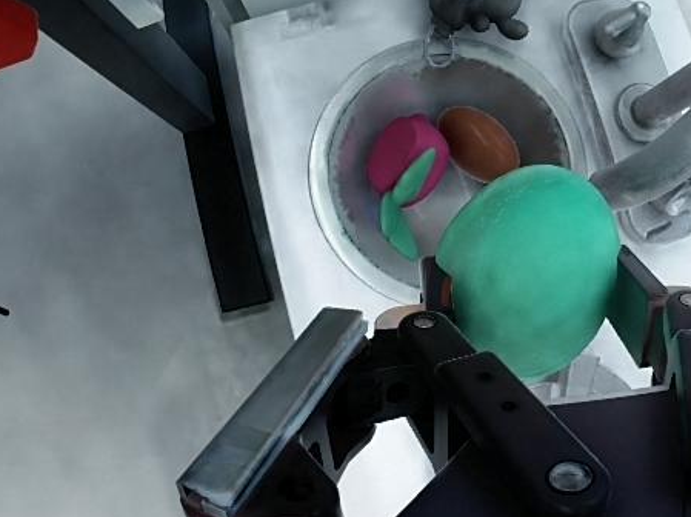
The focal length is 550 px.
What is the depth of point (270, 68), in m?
0.326
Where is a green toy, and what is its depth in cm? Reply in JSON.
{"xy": [510, 277], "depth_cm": 13.4}
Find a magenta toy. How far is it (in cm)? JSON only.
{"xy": [408, 160], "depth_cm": 32.1}
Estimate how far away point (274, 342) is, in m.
0.735
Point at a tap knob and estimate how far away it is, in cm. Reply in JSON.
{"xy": [619, 25], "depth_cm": 26.9}
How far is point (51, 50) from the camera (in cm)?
80.2
